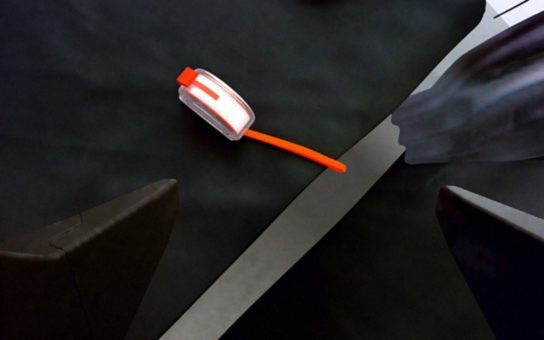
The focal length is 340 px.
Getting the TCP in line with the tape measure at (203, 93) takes 6.6 centimeters left and 0.6 centimeters up.
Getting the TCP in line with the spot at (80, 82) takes 17.9 centimeters left and 0.5 centimeters up.
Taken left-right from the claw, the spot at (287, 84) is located 0.7 centimeters left.
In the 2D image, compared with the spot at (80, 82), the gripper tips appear lower.
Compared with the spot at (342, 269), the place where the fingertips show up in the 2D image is higher.
